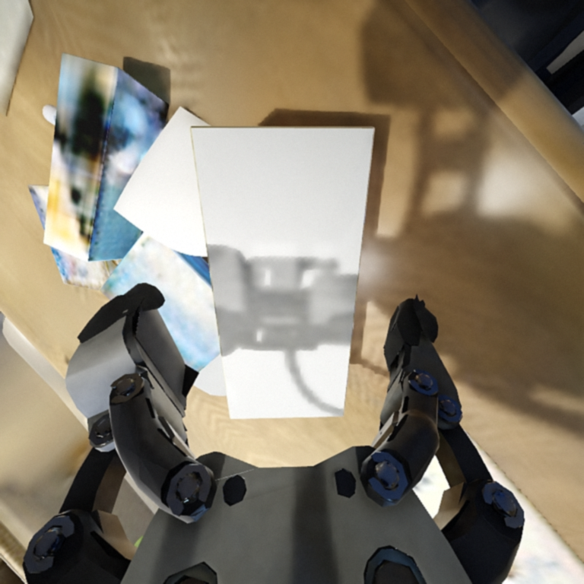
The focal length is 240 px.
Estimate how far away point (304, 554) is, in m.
0.049
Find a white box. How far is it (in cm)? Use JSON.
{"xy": [297, 238], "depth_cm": 11.5}
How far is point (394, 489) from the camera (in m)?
0.053
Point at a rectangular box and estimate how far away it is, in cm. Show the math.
Location: (84, 155)
Edge pixels: (97, 261), (116, 67)
Apparent span = sqrt((116 - 97)^2 + (261 - 67)^2) = 195 px
Real span ≈ 12.1 cm
Distance from the camera = focal length * real span / apparent span = 240 * 12.1 / 195 = 14.9 cm
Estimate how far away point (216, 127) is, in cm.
9.8
